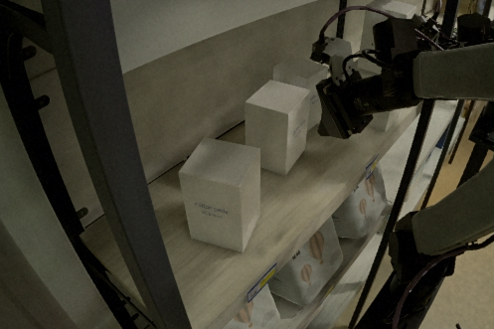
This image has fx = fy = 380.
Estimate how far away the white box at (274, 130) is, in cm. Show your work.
True size ≈ 17.4 cm
Edges: (270, 169), (279, 82)
Size in the image = √((279 - 270)² + (169 - 82)²) = 87 px
Distance from the camera = focal length · true size / size in the image = 380 · 17.4 / 87 = 76.0 cm
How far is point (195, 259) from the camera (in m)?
0.590
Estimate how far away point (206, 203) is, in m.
0.552
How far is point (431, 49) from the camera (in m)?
0.667
